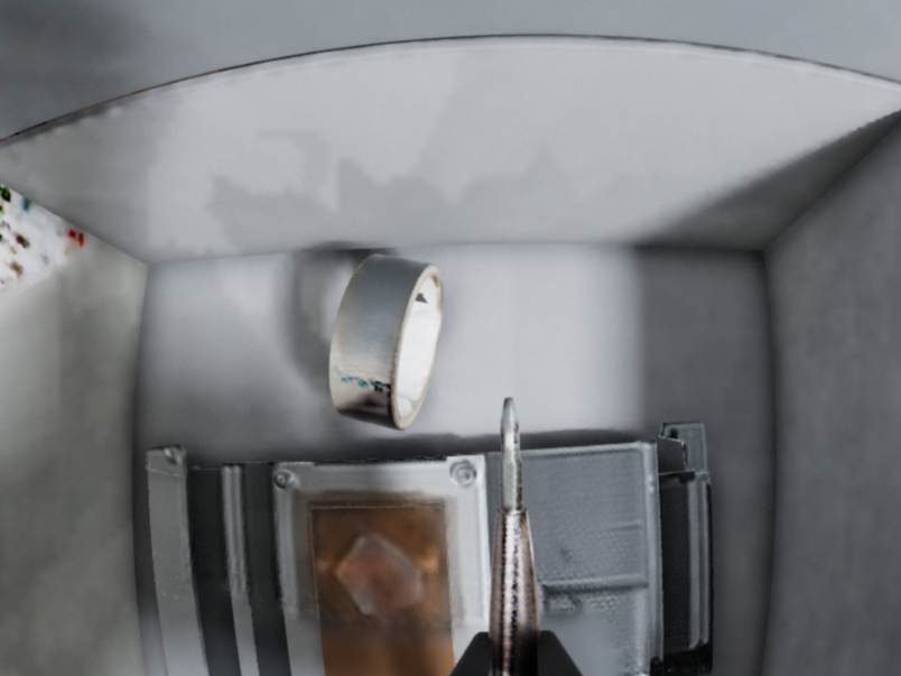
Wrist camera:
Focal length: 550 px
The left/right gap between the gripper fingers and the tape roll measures 0.030 meters to the left.
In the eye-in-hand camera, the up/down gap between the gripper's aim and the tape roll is 0.049 meters up.
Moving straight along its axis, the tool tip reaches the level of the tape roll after 0.041 meters.
